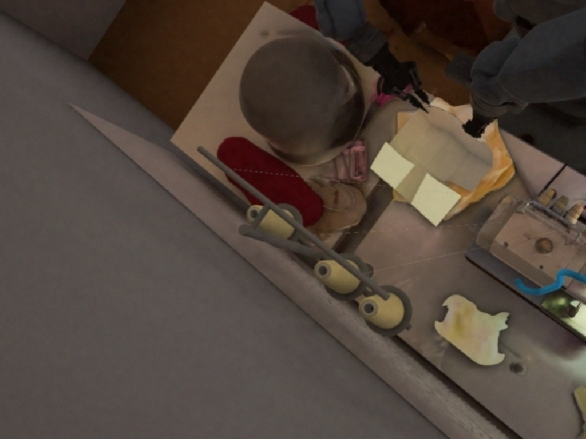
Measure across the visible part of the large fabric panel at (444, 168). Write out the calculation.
True size: about 23.5 cm
Edge pixels: (400, 129), (470, 191)
Size in pixels = sqrt((470 - 400)^2 + (191 - 129)^2) = 94 px
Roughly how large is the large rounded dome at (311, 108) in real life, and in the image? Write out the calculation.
True size: about 33.1 cm
Edge pixels: (258, 48), (346, 147)
Size in pixels = sqrt((346 - 258)^2 + (147 - 48)^2) = 132 px
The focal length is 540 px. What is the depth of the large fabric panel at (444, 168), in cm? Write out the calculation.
Depth = focal length * true size / size in pixels = 540 * 23.5 / 94 = 135.0 cm
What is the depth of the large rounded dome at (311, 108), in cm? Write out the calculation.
Depth = focal length * true size / size in pixels = 540 * 33.1 / 132 = 135.4 cm
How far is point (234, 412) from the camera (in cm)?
51.0
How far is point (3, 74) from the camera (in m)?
1.210
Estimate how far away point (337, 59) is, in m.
1.384
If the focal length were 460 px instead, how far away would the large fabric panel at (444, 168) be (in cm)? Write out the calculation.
Depth = focal length * true size / size in pixels = 460 * 23.5 / 94 = 115.0 cm
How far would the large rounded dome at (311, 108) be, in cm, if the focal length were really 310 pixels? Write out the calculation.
Depth = focal length * true size / size in pixels = 310 * 33.1 / 132 = 77.7 cm
